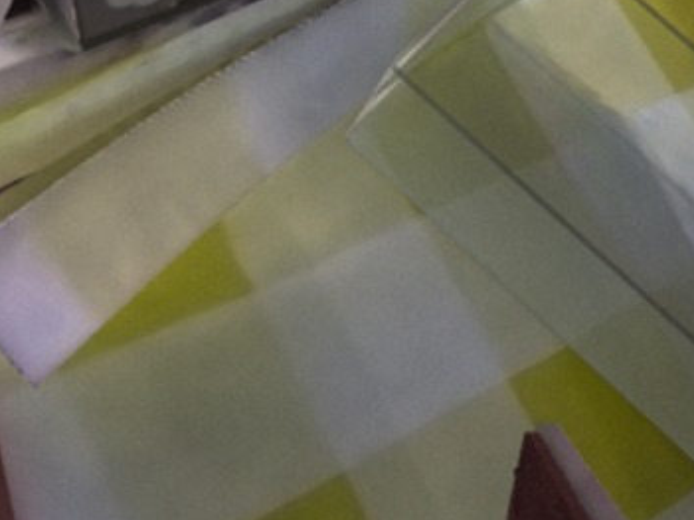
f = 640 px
[INFO] measured depth of the spot at pixel x=576, y=481: 97 millimeters.
[INFO] the clear tray at x=621, y=208 depth: 218 millimeters.
[INFO] distance between the spot at pixel x=64, y=52 and the clear tray at x=621, y=208: 173 millimeters.
[INFO] farther from lens, the spot at pixel x=560, y=447 or the spot at pixel x=64, y=52: The spot at pixel x=64, y=52.
